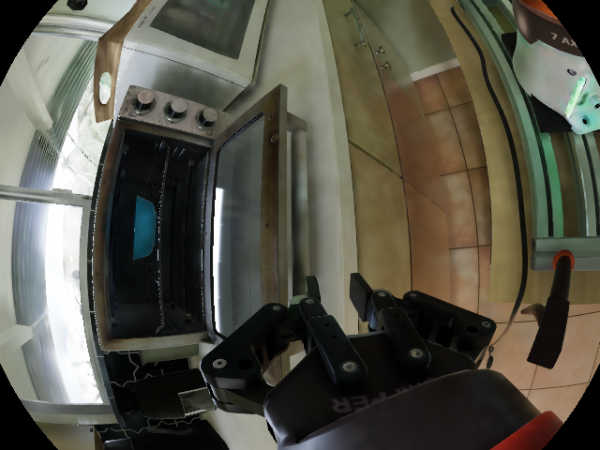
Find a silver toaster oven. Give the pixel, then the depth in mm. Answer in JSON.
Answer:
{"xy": [220, 163], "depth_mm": 344}

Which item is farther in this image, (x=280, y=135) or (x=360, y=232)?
(x=360, y=232)

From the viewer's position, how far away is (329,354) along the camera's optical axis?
7.1 cm

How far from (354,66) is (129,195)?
2.032ft

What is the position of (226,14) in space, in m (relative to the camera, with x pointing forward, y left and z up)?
(0.346, 0.170, 0.486)

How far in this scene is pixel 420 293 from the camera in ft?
0.38

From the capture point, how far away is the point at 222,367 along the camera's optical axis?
6.8 centimetres

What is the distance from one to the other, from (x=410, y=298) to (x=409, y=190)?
1.354ft

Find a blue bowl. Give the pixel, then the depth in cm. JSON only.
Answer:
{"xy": [144, 216], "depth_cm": 30.7}

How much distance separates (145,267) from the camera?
1.595 ft

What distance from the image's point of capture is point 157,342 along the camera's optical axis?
0.867 feet

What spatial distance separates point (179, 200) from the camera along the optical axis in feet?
1.72

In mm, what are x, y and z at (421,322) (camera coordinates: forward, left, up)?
(118, -75, -60)

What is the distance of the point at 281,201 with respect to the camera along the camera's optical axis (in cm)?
22.0

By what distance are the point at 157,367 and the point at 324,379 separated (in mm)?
742

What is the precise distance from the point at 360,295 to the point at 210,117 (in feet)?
1.20

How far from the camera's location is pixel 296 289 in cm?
23.9

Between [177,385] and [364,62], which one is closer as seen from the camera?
[364,62]

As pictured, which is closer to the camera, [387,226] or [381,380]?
[381,380]
